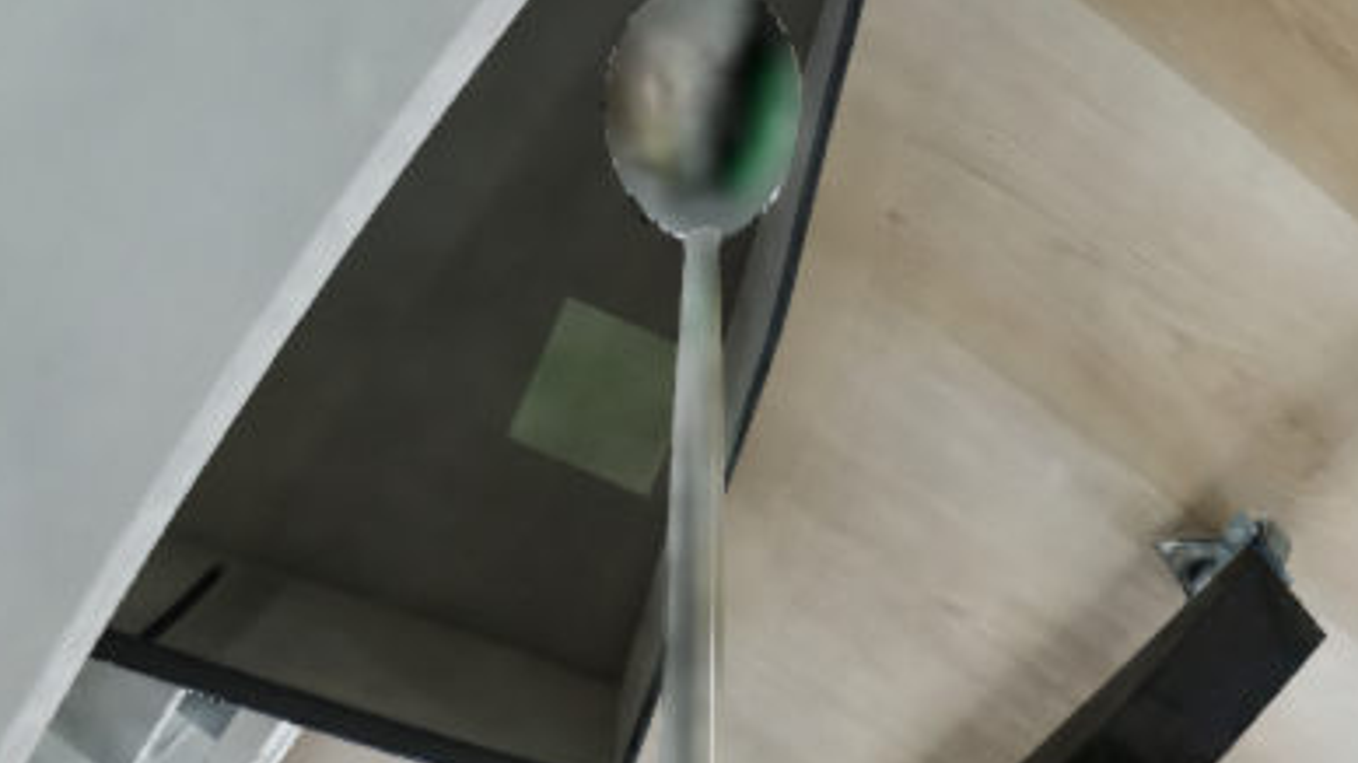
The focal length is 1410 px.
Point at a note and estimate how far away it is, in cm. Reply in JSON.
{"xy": [593, 390], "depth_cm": 45.2}
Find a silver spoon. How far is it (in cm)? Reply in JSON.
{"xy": [691, 117], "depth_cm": 23.2}
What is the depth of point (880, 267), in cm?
83.9
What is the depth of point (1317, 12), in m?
0.82
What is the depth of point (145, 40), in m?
0.24
